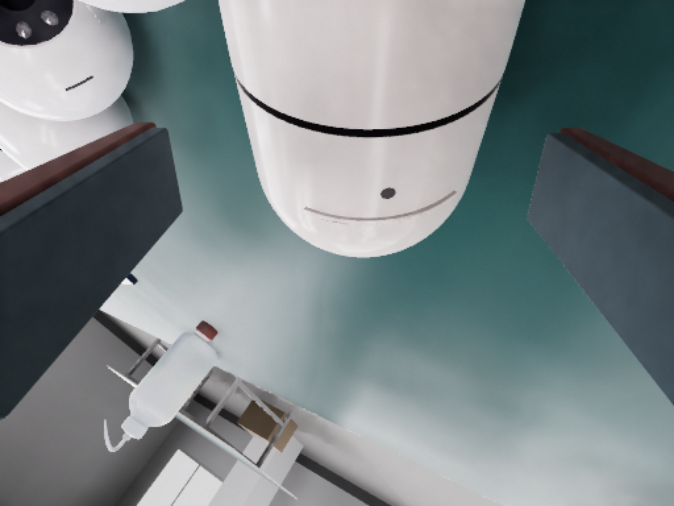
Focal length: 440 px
<question>How much distance separates the camera from point 294,160? Give it in inches. Say it as you would aloud.</question>
<answer>Four inches.</answer>
<question>closer one? the white bottle near 157,410 / point 412,249</question>
<answer>Point 412,249.</answer>
<question>Estimate how far from the lens point 386,121 is. Give it in inches. Say it as you would aloud.</question>
<answer>Three inches.</answer>
